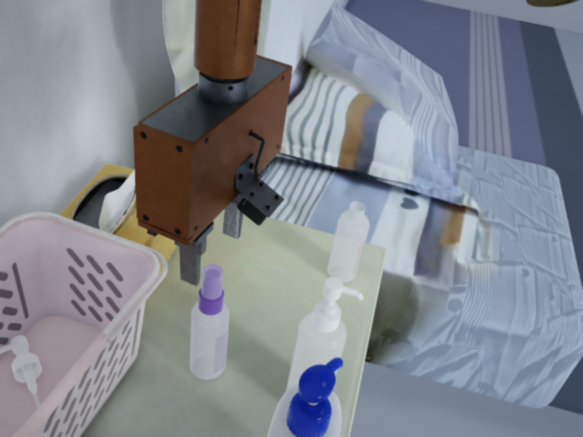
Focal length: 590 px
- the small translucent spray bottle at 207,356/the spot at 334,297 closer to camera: the spot at 334,297
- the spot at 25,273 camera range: 61.0 centimetres
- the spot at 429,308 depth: 93.6 centimetres
